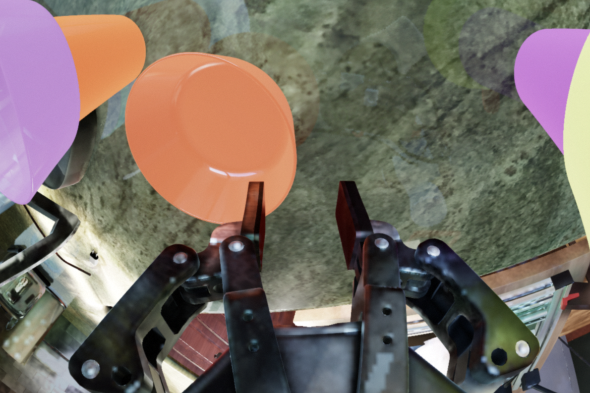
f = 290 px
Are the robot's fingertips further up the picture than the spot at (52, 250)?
Yes.
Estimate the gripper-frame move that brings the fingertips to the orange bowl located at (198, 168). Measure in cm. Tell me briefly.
Go 7.7 cm left, 3.5 cm down and 8.3 cm forward.
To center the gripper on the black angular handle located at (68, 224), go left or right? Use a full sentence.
For alignment with the black angular handle located at (68, 224), the direction of travel is left.
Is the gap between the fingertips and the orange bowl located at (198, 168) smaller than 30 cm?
Yes
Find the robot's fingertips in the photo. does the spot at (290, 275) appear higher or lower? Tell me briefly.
In the photo, the spot at (290, 275) appears lower than the robot's fingertips.
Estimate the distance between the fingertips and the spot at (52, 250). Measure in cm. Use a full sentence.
The distance separating the spot at (52, 250) from the fingertips is 26.7 cm.
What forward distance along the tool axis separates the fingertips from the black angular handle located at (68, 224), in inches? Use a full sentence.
For the fingertips to be even with the black angular handle located at (68, 224), the arm must advance 2.8 in.
